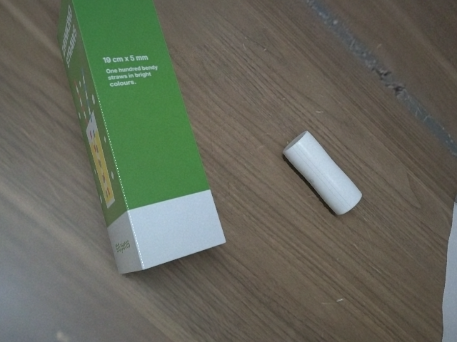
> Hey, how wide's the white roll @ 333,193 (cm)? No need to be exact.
3
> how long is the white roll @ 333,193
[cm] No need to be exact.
8
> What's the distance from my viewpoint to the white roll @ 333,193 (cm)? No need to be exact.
38
